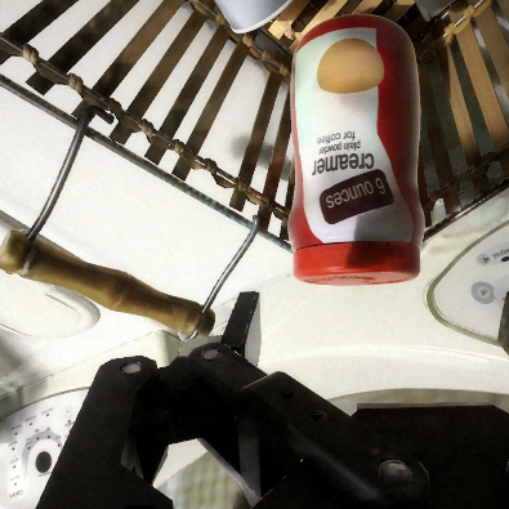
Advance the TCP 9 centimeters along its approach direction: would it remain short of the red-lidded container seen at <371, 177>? no
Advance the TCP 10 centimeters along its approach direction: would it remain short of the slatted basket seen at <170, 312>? no
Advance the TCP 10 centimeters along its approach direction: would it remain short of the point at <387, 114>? no
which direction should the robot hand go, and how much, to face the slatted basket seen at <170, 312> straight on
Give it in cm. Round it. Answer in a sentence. Move the gripper 10 centimeters to the left and 4 centimeters down.
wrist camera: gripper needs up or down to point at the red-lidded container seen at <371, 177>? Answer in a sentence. It's up.
